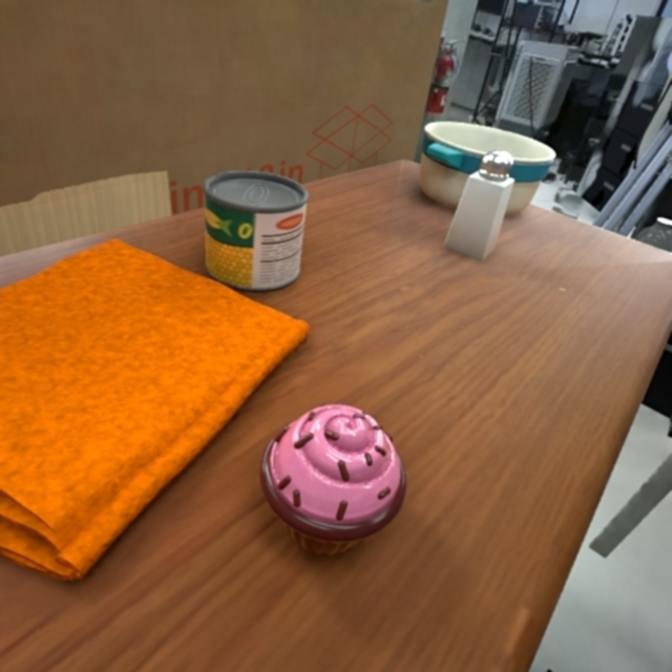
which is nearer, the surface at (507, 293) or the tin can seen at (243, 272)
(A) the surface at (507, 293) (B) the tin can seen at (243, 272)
B
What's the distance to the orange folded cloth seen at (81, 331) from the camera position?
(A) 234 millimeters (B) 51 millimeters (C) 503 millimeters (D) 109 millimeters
A
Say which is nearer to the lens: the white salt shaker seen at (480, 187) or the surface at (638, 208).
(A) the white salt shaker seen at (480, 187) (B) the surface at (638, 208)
A
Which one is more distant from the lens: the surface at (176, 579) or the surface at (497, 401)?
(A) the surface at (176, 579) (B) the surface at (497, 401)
B
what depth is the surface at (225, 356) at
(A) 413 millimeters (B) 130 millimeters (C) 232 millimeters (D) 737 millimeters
C
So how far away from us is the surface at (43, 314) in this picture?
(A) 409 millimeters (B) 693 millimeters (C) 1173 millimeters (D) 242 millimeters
D
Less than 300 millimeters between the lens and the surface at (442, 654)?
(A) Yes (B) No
A
